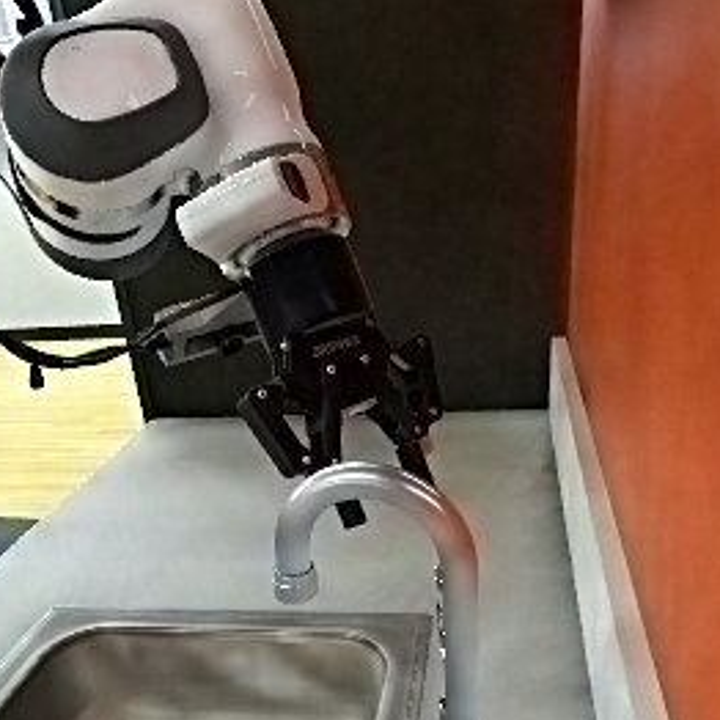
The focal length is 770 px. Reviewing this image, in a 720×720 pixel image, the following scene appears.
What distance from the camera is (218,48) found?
1.641 ft

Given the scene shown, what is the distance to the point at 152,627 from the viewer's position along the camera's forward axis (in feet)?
2.115

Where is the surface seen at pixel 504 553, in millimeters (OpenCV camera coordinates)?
(141, 198, 725)

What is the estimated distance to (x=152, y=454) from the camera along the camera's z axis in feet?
3.475

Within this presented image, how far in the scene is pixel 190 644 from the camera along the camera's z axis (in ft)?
2.098

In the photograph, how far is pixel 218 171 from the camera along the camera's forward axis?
49.7 centimetres

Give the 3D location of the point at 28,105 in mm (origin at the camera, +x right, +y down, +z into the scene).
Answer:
(-176, -121, 457)

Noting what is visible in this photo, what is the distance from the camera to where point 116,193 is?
1.575 ft

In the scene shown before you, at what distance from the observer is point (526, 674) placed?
545 millimetres

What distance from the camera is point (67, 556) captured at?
0.790 m

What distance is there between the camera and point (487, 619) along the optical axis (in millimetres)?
619
